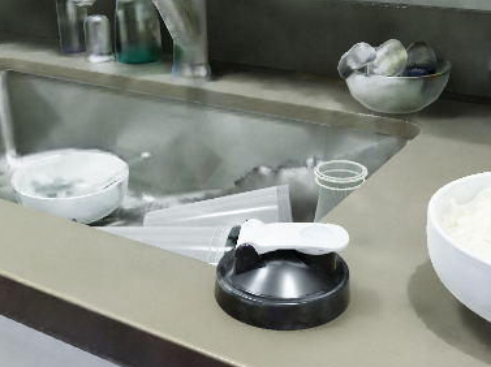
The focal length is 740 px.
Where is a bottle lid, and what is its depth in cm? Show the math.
Position in the image: (315, 280)
Opposite edges: (216, 271), (350, 280)
Span in the image = sqrt((350 - 216)^2 + (280 - 271)^2) = 134 px
Real span: about 9.3 cm
Distance from the camera = focal length * real span / span in the image = 740 * 9.3 / 134 = 51.4 cm
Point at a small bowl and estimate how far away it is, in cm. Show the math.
Position in the image: (366, 87)
Opposite edges: (351, 94), (447, 80)
Span in the image = sqrt((447 - 351)^2 + (94 - 80)^2) = 97 px
Real span: about 11.1 cm
Distance from the camera = focal length * real span / span in the image = 740 * 11.1 / 97 = 84.7 cm
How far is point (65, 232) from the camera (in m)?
0.63
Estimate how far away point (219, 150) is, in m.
1.02
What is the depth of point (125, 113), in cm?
109.8
